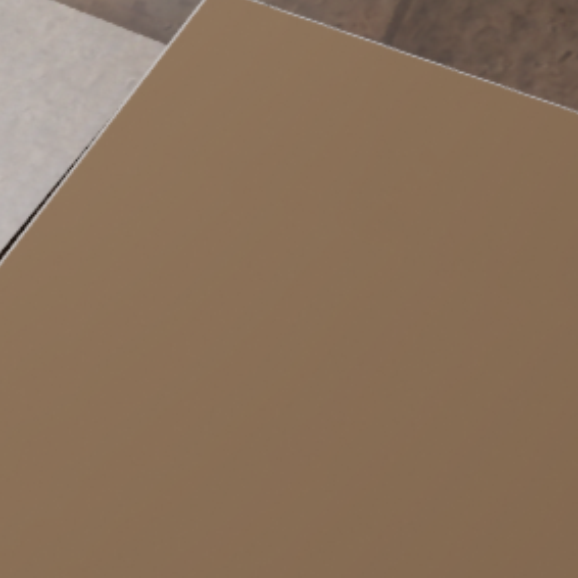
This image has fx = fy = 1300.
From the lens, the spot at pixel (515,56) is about 45.8 centimetres away.
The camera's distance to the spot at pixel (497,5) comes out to 47.2 centimetres.
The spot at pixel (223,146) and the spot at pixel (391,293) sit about 5.5 centimetres from each other.
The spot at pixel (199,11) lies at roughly 32.1 centimetres from the camera.
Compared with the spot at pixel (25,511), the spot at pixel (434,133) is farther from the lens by 4.3 centimetres.
